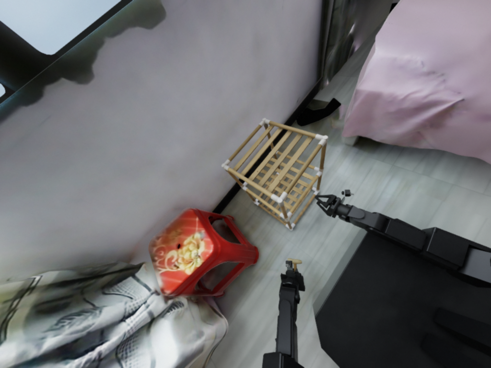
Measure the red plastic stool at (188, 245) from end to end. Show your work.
True size: about 50.8 cm
Endpoints: (168, 223), (226, 287)
Size in pixels = sqrt((226 - 168)^2 + (287 - 223)^2) = 86 px
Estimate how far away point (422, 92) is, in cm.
65.1
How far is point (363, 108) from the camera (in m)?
0.856
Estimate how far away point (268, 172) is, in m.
0.636
